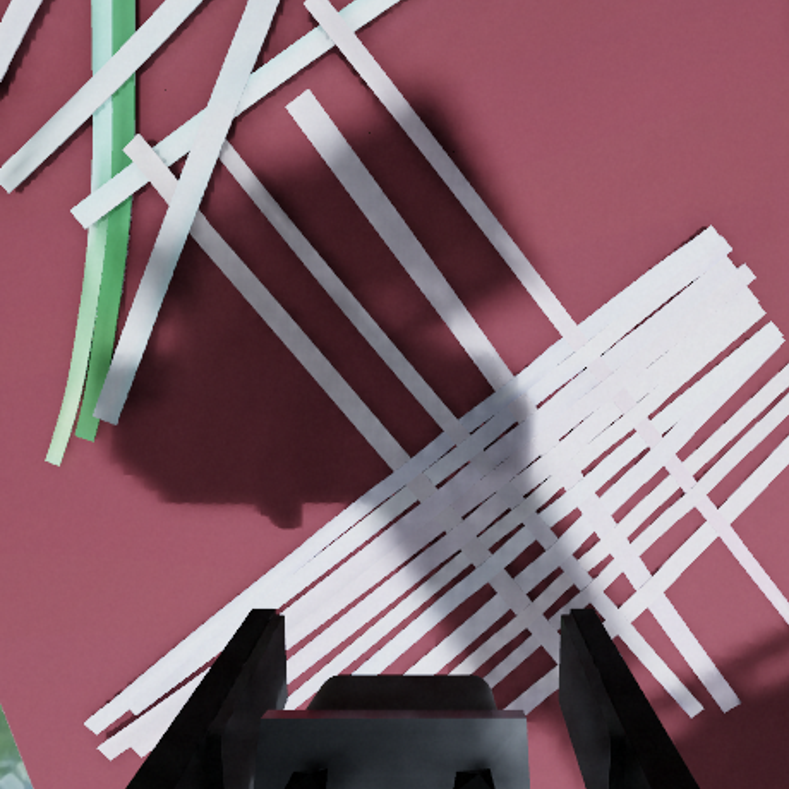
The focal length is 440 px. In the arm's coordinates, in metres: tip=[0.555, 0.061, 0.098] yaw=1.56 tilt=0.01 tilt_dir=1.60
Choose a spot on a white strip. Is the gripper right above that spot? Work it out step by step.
White strip: at (23, 2)
Spot straight below the gripper: (427, 533)
Offset right in the image ≈ -0.152 m
Offset up in the image ≈ 0.215 m
Image right, in the arm's axes = (cos(yaw), sin(yaw)) = (cos(1.56), sin(1.56)) = (0.011, 1.000)
Image up, in the arm's axes = (-sin(yaw), cos(yaw)) = (-1.000, 0.011)
Move = offset right × image right + offset up × image up = -0.152 × (0.011, 1.000) + 0.215 × (-1.000, 0.011) = (-0.217, -0.150) m
Target = tip + move = (0.555, 0.061) + (-0.217, -0.150) = (0.338, -0.089) m
Distance to move = √((-0.217)² + (-0.150)²) = 0.264 m
Lined up (within 0.02 m)? 0.264 ≥ 0.02, so no
